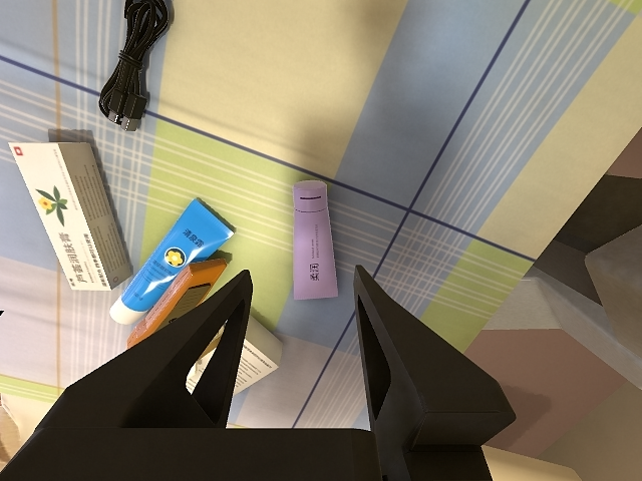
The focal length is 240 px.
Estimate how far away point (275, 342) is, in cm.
27.3
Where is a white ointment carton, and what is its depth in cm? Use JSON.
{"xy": [75, 241], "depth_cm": 20.5}
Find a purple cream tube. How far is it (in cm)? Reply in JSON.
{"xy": [319, 280], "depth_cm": 23.8}
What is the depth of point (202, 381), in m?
0.101
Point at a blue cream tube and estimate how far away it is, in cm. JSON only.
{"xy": [132, 305], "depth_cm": 22.8}
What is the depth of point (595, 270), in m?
0.247
